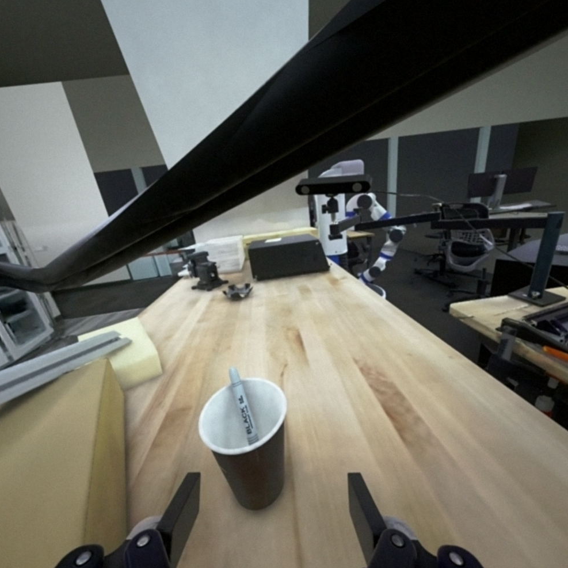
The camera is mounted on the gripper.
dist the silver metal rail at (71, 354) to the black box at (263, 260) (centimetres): 68.5
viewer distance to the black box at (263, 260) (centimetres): 96.7
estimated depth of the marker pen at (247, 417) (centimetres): 25.1
